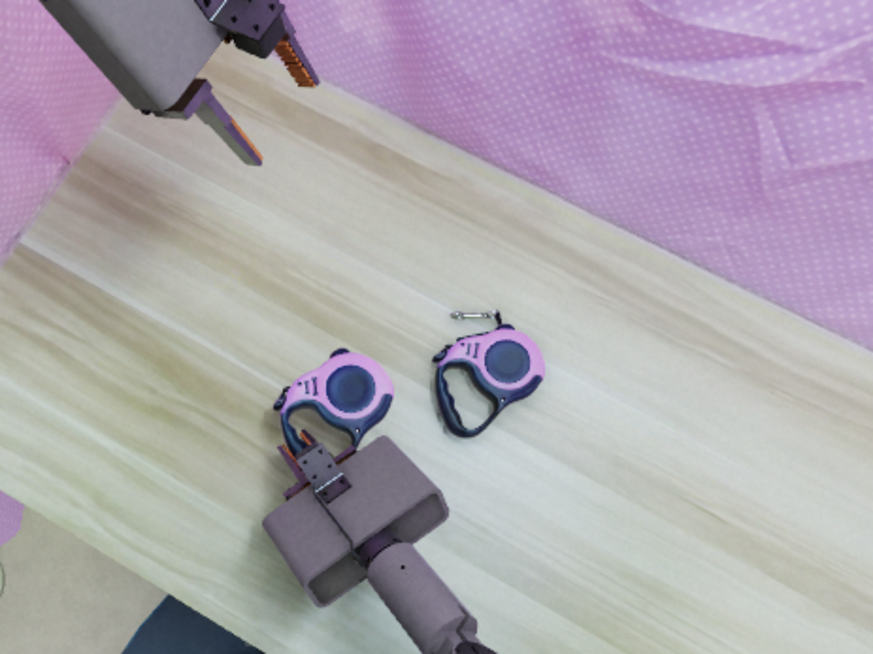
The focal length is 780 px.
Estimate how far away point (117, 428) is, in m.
0.843
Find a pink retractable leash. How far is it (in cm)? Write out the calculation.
Location: (344, 394)
Opposite edges: (307, 371), (360, 441)
Apparent span = √((360 − 307)² + (441 − 371)²) = 88 px
Physical span ≈ 8.6 cm
Distance = focal length × physical span ÷ apparent span = 780 × 8.6 ÷ 88 = 76.2 cm
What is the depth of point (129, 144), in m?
0.920
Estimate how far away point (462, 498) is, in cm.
81.7
